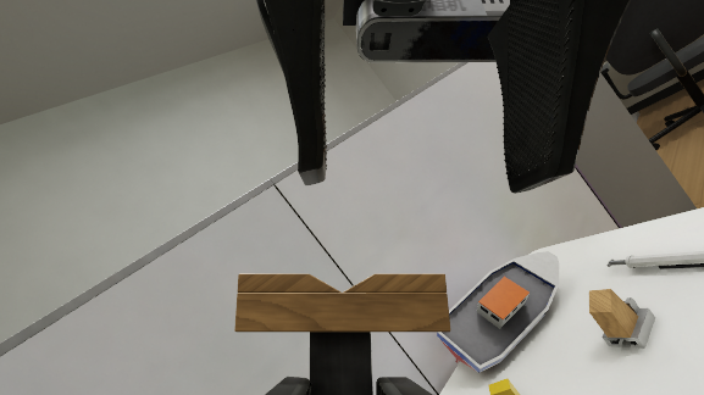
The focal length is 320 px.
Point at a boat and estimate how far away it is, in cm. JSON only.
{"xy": [524, 298], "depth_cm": 46.9}
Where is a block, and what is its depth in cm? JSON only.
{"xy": [338, 339], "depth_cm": 7.3}
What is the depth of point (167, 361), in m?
0.383
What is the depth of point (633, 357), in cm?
35.0
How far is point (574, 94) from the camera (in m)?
0.084
